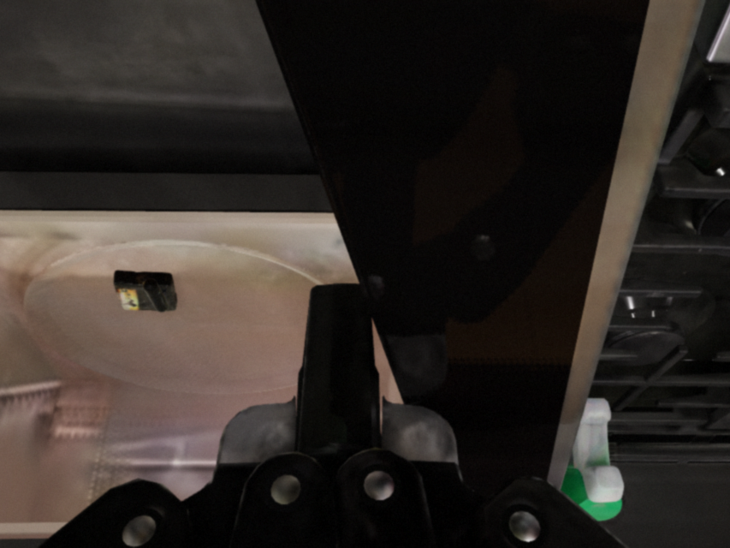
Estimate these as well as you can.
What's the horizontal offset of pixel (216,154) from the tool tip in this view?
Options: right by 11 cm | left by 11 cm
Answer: left by 11 cm
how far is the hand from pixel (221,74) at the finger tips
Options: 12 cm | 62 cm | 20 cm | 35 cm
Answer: 35 cm
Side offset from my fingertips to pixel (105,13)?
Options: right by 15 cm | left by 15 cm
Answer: left by 15 cm
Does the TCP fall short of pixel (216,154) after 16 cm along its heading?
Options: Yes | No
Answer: Yes
